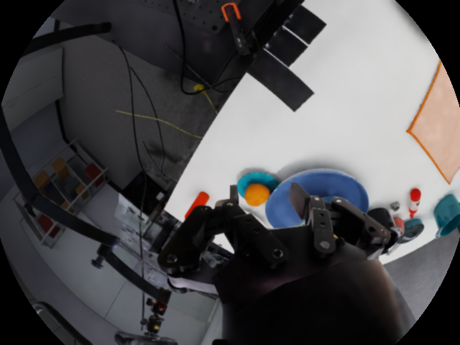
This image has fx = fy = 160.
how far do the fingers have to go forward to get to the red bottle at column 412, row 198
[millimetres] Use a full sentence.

Measured along the approach axis, the fingertips are short of the red bottle at column 412, row 198 by 29 millimetres.

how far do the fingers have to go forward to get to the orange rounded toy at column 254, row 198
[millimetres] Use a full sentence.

Measured along the approach axis, the fingertips are short of the orange rounded toy at column 254, row 198 by 154 millimetres.

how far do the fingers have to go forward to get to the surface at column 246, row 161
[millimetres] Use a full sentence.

Measured along the approach axis, the fingertips are short of the surface at column 246, row 161 by 188 millimetres.

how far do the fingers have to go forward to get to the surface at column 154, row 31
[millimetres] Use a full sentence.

Measured along the approach axis, the fingertips are short of the surface at column 154, row 31 by 190 millimetres.

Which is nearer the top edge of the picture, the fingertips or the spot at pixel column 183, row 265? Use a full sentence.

The fingertips are closer to the top edge than the spot at pixel column 183, row 265.

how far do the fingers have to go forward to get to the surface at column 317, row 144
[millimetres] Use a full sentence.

Measured along the approach axis, the fingertips are short of the surface at column 317, row 144 by 123 millimetres.

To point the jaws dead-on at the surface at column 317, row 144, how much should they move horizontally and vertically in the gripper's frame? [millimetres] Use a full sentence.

To line the gripper up with the surface at column 317, row 144 in its own frame, it should move 125 millimetres right and 29 millimetres up.

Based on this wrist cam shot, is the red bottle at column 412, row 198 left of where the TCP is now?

No

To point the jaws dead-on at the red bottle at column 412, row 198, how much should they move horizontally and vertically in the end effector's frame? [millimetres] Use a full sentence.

The sideways and vertical offset from the gripper's axis to the red bottle at column 412, row 198 is 396 millimetres right and 55 millimetres down.

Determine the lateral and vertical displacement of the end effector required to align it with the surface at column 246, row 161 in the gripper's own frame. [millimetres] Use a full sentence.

The sideways and vertical offset from the gripper's axis to the surface at column 246, row 161 is 2 millimetres left and 23 millimetres down.

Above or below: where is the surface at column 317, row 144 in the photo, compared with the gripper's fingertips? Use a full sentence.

In the photo, the surface at column 317, row 144 is above the gripper's fingertips.

